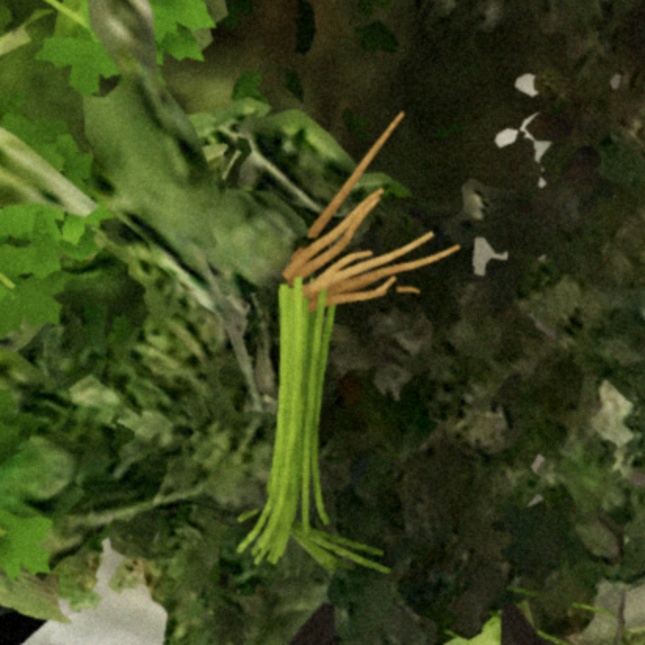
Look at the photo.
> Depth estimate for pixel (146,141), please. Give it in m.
approximately 0.095 metres
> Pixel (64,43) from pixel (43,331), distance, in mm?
approximately 84 millimetres
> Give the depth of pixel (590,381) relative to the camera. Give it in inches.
approximately 7.3 inches
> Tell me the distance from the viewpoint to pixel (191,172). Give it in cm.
approximately 10.0 centimetres
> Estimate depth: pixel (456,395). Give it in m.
approximately 0.169 metres
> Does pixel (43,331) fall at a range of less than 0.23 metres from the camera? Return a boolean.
true
